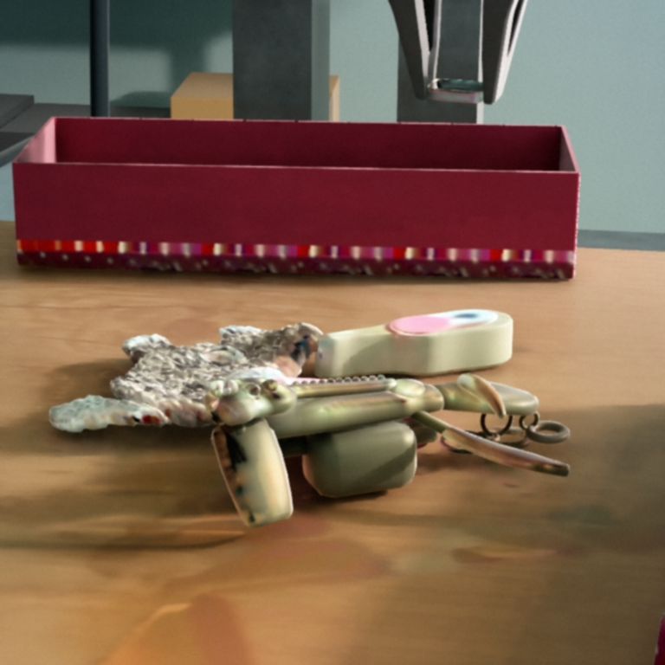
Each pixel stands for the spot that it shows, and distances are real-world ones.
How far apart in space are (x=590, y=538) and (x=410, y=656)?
6.5 cm

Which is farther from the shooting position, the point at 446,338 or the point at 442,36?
the point at 442,36

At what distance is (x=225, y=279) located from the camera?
55.1 centimetres

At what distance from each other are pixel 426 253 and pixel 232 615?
0.221 metres

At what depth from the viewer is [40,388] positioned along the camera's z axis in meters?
0.464

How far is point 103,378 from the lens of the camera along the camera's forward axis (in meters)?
0.471

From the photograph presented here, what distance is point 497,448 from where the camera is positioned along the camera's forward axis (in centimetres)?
39.5

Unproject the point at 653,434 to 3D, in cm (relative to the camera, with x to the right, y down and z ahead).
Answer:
(7.9, 2.5, 43.8)

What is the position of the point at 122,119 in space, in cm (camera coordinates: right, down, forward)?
(-7.2, -7.3, 60.5)

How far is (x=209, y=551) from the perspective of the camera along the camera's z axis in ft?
1.238

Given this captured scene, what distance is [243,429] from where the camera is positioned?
0.383 meters

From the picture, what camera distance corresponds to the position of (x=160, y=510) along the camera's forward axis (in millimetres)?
396

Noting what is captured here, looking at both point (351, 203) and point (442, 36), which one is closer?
point (351, 203)

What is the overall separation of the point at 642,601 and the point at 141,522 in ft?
0.362

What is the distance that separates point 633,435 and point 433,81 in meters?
0.180

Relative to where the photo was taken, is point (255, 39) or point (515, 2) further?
point (255, 39)

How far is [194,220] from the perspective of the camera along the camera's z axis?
1.806ft
